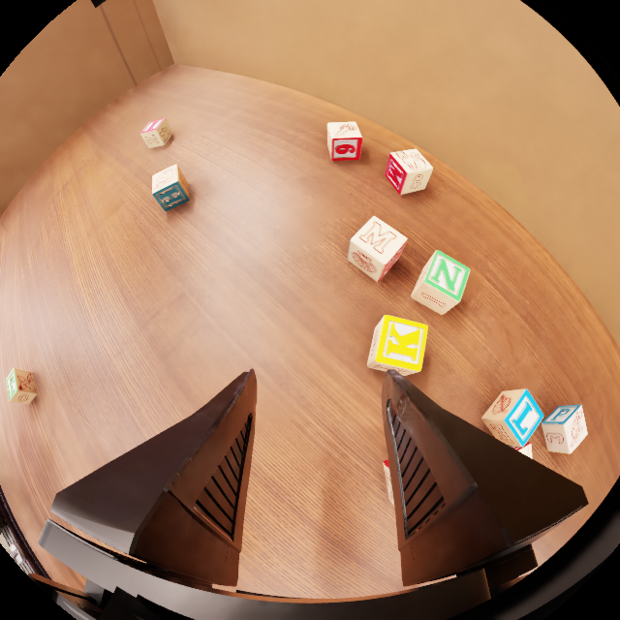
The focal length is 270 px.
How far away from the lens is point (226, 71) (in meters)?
0.347

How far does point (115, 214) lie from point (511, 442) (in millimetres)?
434

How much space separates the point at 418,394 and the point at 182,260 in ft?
0.697

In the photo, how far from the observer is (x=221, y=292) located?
201 mm

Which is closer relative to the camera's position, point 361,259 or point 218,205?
point 361,259

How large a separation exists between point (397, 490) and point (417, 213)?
216 millimetres

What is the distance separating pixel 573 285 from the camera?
0.612 feet

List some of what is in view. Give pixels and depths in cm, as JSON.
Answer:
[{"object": "alphabet block", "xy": [442, 274], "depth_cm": 16.5}]

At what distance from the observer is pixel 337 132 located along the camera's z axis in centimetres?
21.5

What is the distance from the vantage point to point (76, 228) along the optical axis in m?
0.244

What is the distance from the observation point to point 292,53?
24.1 cm

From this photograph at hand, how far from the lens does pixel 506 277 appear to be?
0.633 feet

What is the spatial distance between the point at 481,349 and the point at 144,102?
66.3cm

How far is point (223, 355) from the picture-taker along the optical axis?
0.185 m

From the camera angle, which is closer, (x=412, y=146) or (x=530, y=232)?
(x=530, y=232)

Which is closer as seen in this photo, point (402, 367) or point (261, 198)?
point (402, 367)

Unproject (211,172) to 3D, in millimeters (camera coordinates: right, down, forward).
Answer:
(-105, -146, 246)

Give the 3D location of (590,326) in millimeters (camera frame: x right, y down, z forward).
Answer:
(298, 18, 171)
